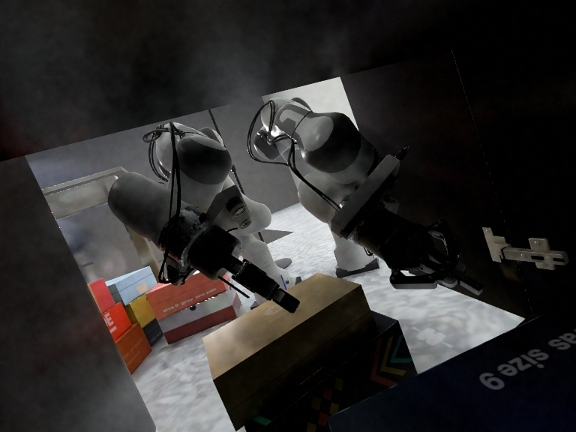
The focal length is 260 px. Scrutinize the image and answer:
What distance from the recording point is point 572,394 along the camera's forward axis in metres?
0.170

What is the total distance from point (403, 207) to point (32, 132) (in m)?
0.643

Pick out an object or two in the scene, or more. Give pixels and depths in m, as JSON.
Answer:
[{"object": "tan cardboard shoe box", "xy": [281, 361], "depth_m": 0.402}]

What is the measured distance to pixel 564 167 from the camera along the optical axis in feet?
0.994

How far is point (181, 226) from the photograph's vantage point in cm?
38.1

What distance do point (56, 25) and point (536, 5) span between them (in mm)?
423

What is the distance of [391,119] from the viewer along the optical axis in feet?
1.795

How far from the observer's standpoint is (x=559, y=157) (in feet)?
0.994

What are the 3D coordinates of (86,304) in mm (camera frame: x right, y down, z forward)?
(-347, 153, 443)

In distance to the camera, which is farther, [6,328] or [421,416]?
[6,328]

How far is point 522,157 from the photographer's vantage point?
1.100ft

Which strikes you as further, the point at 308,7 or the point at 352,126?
the point at 352,126

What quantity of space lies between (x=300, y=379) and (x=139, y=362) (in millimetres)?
856

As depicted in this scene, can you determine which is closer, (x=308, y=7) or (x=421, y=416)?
(x=308, y=7)

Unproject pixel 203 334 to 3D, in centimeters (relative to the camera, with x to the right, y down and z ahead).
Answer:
(-33.3, 46.9, 101.4)

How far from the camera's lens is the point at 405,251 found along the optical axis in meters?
0.382

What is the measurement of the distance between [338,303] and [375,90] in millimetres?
451

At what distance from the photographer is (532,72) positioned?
29.6cm
